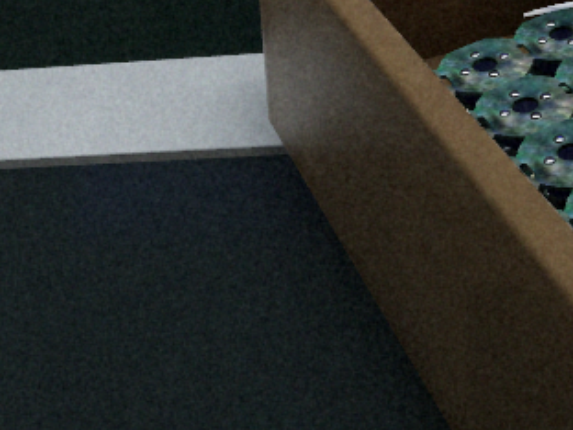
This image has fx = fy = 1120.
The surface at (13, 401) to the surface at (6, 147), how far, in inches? 3.5
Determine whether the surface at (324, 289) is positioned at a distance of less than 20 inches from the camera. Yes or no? Yes
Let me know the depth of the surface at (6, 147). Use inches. 11.1
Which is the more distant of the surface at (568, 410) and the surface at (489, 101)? surface at (489, 101)
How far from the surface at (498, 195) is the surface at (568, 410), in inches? 1.2
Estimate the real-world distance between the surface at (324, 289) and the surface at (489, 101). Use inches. 2.0
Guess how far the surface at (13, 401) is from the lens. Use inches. 8.4
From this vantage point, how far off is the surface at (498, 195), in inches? 5.9
